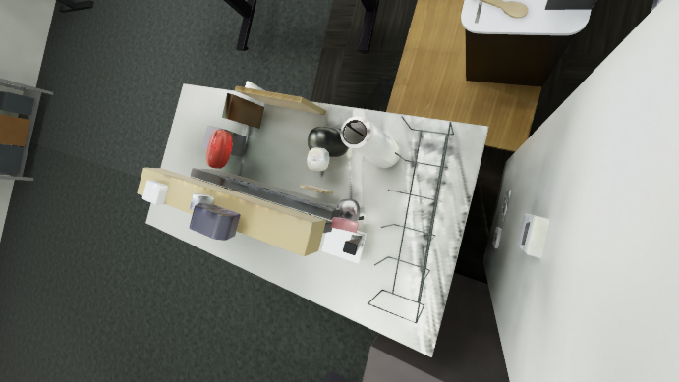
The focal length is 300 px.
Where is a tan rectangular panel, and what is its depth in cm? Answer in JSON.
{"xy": [275, 96], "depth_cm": 66.3}
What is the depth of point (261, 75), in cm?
223.9
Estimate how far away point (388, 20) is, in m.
1.882
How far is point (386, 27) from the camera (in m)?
1.881
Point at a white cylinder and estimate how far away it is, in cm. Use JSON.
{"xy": [378, 149], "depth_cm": 53.7}
